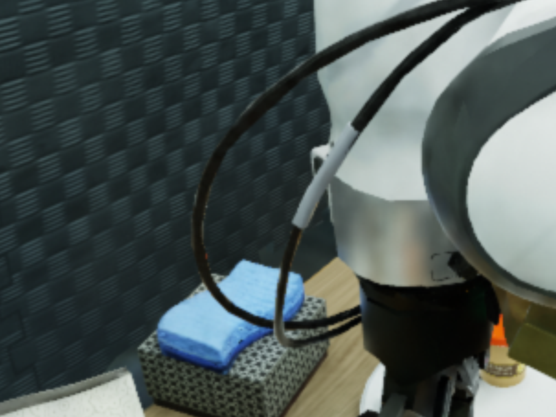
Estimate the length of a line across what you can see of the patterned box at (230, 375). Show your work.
True span ≈ 12.6 cm
Edge pixels: (141, 364), (300, 385)
Span in pixels = √((300 - 141)² + (385 - 364)²) = 160 px
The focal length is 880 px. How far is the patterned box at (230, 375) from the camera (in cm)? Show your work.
Distance = focal length × true span / span in pixels = 880 × 12.6 / 160 = 69.3 cm
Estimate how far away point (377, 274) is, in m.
0.41
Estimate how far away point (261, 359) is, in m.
0.67
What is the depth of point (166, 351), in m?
0.67
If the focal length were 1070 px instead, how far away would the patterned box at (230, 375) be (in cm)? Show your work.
Distance = focal length × true span / span in pixels = 1070 × 12.6 / 160 = 84.3 cm
